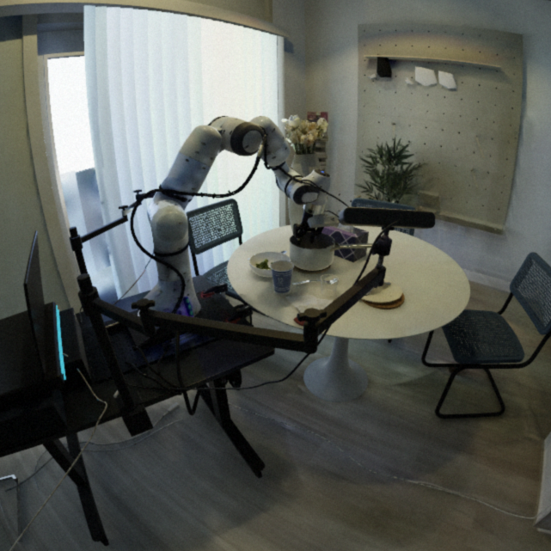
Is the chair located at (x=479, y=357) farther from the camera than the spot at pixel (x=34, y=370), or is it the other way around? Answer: The chair located at (x=479, y=357)
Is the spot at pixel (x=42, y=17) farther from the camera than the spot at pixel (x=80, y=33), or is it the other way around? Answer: The spot at pixel (x=80, y=33)
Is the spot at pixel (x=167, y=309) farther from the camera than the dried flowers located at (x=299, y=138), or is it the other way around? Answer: The dried flowers located at (x=299, y=138)
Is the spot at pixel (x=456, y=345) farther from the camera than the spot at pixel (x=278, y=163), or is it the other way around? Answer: The spot at pixel (x=456, y=345)
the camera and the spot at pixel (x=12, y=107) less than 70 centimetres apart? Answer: No
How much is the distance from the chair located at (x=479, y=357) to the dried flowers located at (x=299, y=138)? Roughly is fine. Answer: 134 centimetres
